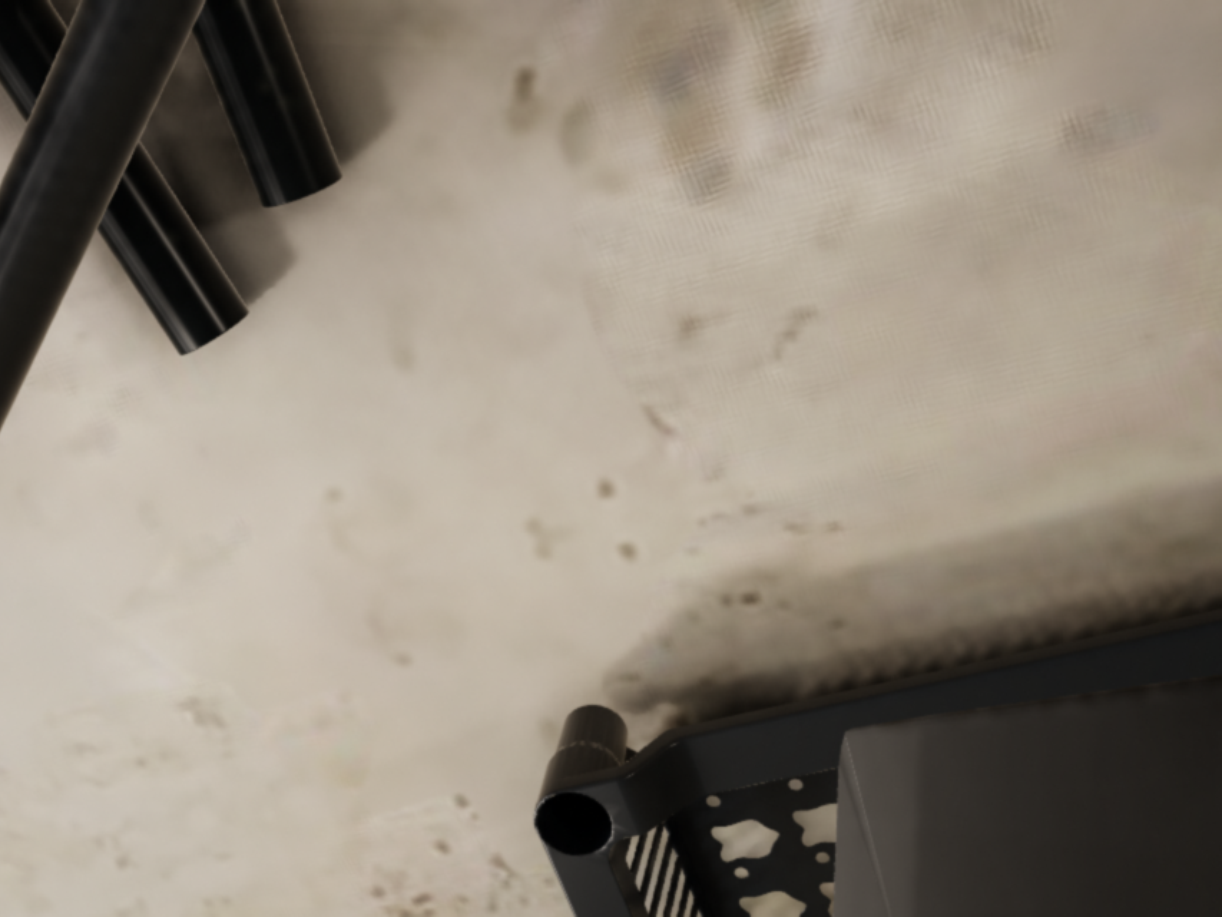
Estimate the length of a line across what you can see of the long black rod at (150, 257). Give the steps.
Actual size: about 1.7 cm
Opposite edges: (125, 273), (196, 228)
Size in the image = sqrt((196 - 125)^2 + (273 - 228)^2) = 84 px
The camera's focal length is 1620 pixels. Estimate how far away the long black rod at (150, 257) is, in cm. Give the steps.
Distance from the camera = focal length * actual size / size in the image = 1620 * 1.7 / 84 = 32.8 cm
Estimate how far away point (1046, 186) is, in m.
0.307
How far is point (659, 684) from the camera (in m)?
0.369
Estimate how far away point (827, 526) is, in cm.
34.4
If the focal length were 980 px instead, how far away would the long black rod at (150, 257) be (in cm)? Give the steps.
Distance from the camera = focal length * actual size / size in the image = 980 * 1.7 / 84 = 19.8 cm
